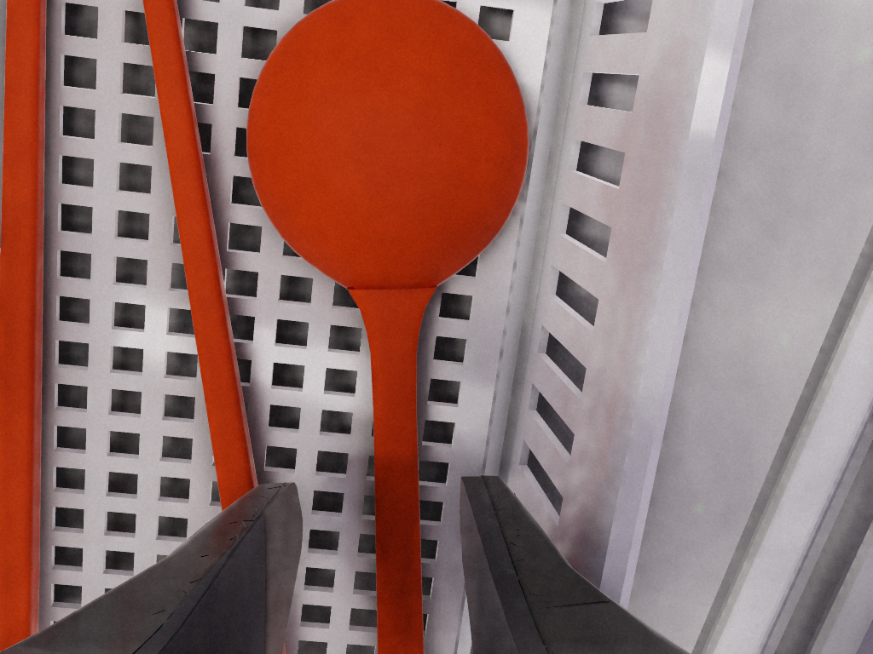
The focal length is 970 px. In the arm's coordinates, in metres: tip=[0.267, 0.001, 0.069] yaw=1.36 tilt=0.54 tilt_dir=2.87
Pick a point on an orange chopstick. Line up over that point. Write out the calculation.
Orange chopstick: pixel (200, 237)
Spot straight below the gripper: (374, 411)
Error right in the image ≈ -0.025 m
Error up in the image ≈ 0.029 m
Image right, in the arm's axes = (cos(yaw), sin(yaw)) = (cos(1.36), sin(1.36)) = (0.209, 0.978)
Image up, in the arm's axes = (-sin(yaw), cos(yaw)) = (-0.978, 0.209)
Move = error right × image right + error up × image up = -0.025 × (0.209, 0.978) + 0.029 × (-0.978, 0.209) = (-0.034, -0.018) m
New position = tip + move = (0.267, 0.001) + (-0.034, -0.018) = (0.233, -0.017) m
Length of the move = √((-0.034)² + (-0.018)²) = 0.038 m
Lined up to begin with (within 0.02 m)? 0.038 ≥ 0.02, so no
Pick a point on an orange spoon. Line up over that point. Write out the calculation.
Orange spoon: pixel (393, 193)
Spot straight below the gripper: (374, 411)
Error right in the image ≈ 0.003 m
Error up in the image ≈ 0.037 m
Image right, in the arm's axes = (cos(yaw), sin(yaw)) = (cos(1.36), sin(1.36)) = (0.209, 0.978)
Image up, in the arm's axes = (-sin(yaw), cos(yaw)) = (-0.978, 0.209)
Move = error right × image right + error up × image up = 0.003 × (0.209, 0.978) + 0.037 × (-0.978, 0.209) = (-0.036, 0.011) m
New position = tip + move = (0.267, 0.001) + (-0.036, 0.011) = (0.231, 0.012) m
Length of the move = √((-0.036)² + 0.011²) = 0.038 m
Lined up to begin with (within 0.02 m)? 0.038 ≥ 0.02, so no
